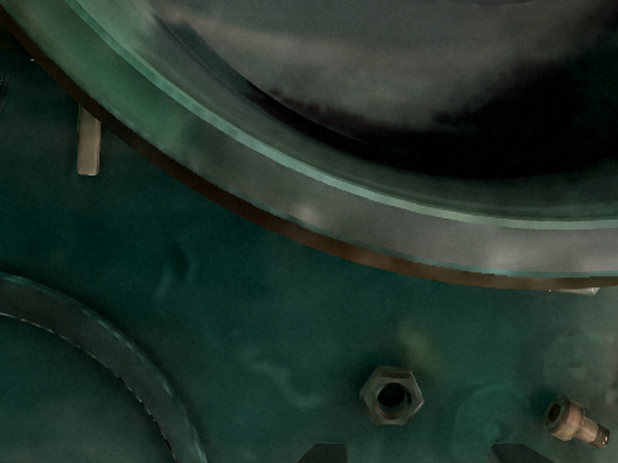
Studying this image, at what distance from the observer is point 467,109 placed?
0.296 ft

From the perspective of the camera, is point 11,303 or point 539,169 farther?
point 11,303

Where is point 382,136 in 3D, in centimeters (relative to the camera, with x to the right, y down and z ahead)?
(0.8, -1.0, 9.1)

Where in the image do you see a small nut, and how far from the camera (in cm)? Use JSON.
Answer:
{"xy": [379, 376], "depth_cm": 13.5}

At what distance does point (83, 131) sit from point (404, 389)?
0.205ft

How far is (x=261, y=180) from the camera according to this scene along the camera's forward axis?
0.198 feet

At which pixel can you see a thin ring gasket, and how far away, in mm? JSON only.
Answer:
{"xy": [24, 304], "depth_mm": 137}

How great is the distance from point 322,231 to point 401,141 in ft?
0.11

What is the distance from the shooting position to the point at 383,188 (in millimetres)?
65

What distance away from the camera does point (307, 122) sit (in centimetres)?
9.1

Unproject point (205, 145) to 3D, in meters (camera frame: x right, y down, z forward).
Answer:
(-0.007, -0.006, 0.060)

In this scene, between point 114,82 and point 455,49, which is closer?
point 114,82

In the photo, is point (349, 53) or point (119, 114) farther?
point (349, 53)

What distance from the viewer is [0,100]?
0.438ft

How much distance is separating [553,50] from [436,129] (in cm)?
1.5

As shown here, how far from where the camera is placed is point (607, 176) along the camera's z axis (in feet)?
0.27

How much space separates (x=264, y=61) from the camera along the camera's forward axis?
0.297 ft

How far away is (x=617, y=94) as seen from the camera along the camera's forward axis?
8.9 centimetres

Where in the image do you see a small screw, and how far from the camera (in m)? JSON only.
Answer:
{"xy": [568, 411], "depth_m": 0.134}

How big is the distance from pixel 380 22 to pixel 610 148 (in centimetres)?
2.7
